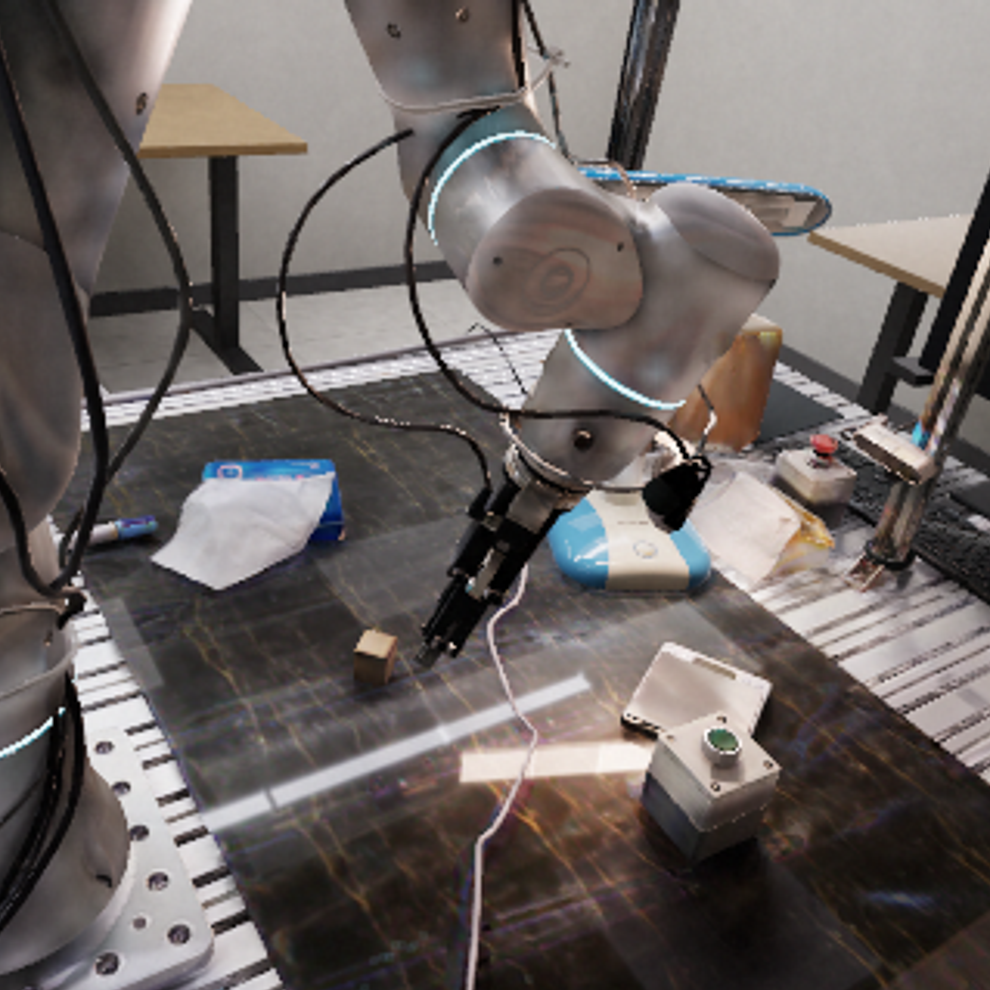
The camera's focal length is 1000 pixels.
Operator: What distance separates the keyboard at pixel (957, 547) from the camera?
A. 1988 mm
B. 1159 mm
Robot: B
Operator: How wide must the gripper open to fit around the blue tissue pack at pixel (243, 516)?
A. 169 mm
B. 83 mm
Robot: A
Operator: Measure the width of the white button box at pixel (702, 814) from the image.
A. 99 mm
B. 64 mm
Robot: A
